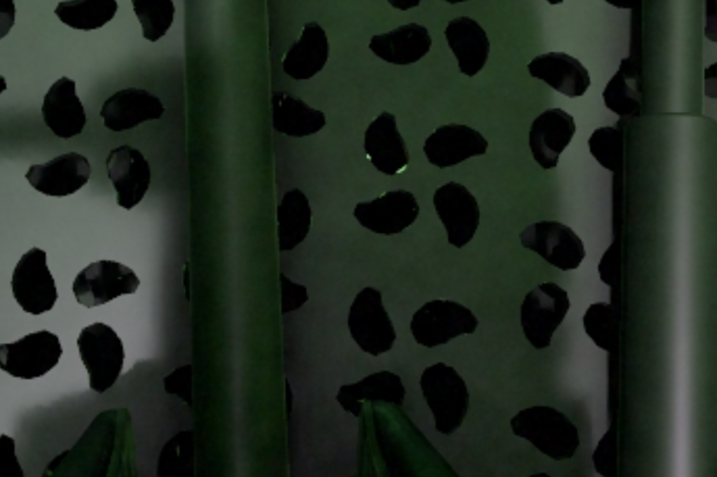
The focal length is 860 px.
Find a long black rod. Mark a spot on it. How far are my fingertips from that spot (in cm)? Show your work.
Where the fingertips would meet: at (240, 456), depth ≈ 9.5 cm
Long black rod: at (236, 409), depth ≈ 10.2 cm
Ahead = object depth − fingertip depth = 10.2 − 9.5 = 0.7 cm
Right of the fingertips ≈ -0.1 cm
Down from the fingertips ≈ -0.3 cm
Straight-line distance = √(ahead² + right² + down²) = √(0.7² + (-0.1)² + (-0.3)²) = 0.8 cm
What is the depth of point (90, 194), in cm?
11.9
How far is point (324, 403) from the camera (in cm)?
11.3
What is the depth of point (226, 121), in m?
0.11
